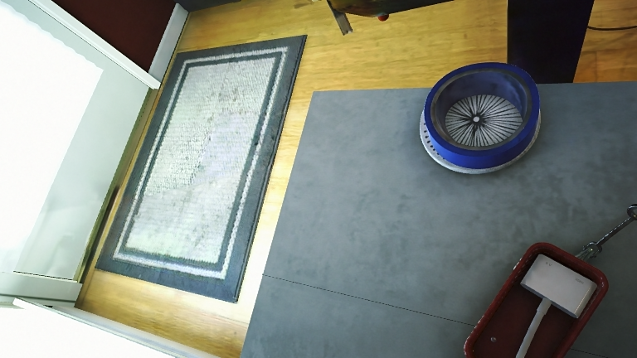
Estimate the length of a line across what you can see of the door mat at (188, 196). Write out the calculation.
Physical size ≈ 109.5 cm
Opposite edges: (165, 285), (228, 45)
Size in pixels = √((228 − 165)² + (285 − 45)²) = 248 px
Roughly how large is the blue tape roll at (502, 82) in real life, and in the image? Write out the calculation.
Physical size ≈ 9.8 cm
Opposite edges: (481, 62), (481, 168)
Size in pixels = 168 − 62 = 106 px
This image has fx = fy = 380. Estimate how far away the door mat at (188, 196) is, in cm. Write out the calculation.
Distance = focal length × physical size ÷ size in pixels = 380 × 109.5 ÷ 248 = 167.8 cm
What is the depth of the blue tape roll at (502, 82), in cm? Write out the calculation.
Distance = focal length × physical size ÷ size in pixels = 380 × 9.8 ÷ 106 = 35.1 cm
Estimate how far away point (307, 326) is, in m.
0.355
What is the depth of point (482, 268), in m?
0.312
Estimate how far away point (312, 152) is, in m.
0.426
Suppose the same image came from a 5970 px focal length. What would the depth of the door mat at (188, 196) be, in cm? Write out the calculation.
Distance = focal length × physical size ÷ size in pixels = 5970 × 109.5 ÷ 248 = 2635.9 cm
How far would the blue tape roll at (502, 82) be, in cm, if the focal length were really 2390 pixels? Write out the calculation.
Distance = focal length × physical size ÷ size in pixels = 2390 × 9.8 ÷ 106 = 221.0 cm
